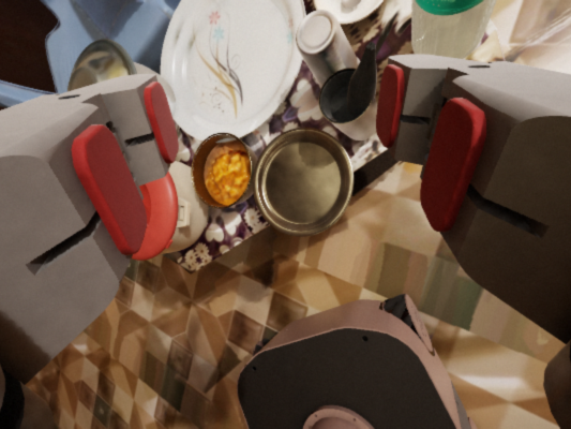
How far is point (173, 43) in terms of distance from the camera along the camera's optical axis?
506 millimetres

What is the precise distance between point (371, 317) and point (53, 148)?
672 millimetres

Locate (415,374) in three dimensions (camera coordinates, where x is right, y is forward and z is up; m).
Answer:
(0.254, 0.533, -0.315)

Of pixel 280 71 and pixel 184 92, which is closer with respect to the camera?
pixel 280 71

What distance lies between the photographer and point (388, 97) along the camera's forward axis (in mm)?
113

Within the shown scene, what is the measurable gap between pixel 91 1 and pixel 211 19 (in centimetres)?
45.4

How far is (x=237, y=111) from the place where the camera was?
0.477 metres

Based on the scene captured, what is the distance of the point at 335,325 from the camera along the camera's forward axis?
618 millimetres

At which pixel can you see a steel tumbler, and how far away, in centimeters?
(367, 123), 32.0 centimeters

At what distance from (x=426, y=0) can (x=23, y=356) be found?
0.348 metres

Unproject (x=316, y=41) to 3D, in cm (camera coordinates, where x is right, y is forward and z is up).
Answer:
(3.4, 30.1, 19.3)

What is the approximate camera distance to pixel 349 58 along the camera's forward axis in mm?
338

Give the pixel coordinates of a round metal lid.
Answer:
(295, 203)

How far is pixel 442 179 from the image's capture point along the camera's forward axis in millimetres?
67

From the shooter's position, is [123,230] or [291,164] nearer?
[123,230]

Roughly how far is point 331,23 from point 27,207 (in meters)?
0.335

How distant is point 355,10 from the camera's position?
387 millimetres

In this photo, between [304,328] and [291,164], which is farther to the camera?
[304,328]

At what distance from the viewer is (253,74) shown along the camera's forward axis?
1.512 ft
